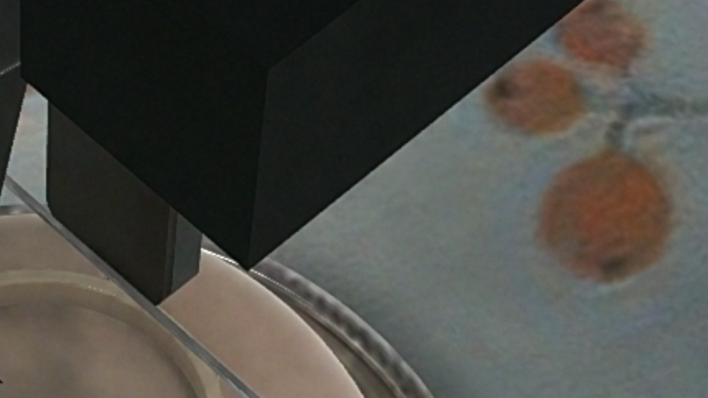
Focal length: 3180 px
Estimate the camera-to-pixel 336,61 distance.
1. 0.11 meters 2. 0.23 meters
2
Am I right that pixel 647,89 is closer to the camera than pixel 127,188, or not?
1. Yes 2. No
2
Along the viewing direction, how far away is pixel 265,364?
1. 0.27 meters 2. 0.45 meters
2
